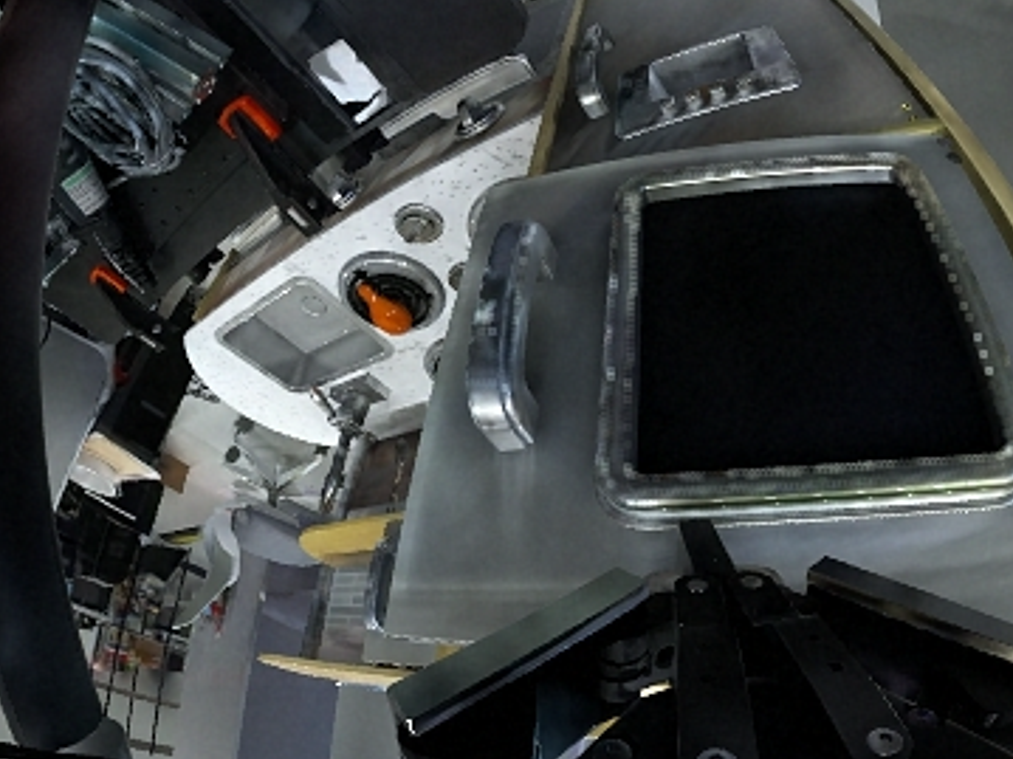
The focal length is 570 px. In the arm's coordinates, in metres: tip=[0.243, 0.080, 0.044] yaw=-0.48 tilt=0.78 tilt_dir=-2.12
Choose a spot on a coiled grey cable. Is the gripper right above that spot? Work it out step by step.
Coiled grey cable: pixel (134, 74)
Spot straight below the gripper: (690, 510)
Gap right in the picture ~ -0.277 m
Gap up in the picture ~ 0.097 m
Picture right, in the arm's axes = (cos(yaw), sin(yaw)) = (cos(-0.48), sin(-0.48)) = (0.887, -0.462)
Picture up, in the arm's axes = (-sin(yaw), cos(yaw)) = (0.462, 0.887)
Move = gap right * picture right + gap up * picture up = -0.277 * (0.887, -0.462) + 0.097 * (0.462, 0.887) = (-0.201, 0.214) m
New position = tip + move = (0.243, 0.080) + (-0.201, 0.214) = (0.042, 0.294) m
Distance to move = sqrt((-0.201)**2 + 0.214**2) = 0.294 m
Lined up (within 0.02 m)? 0.294 >= 0.02, so no
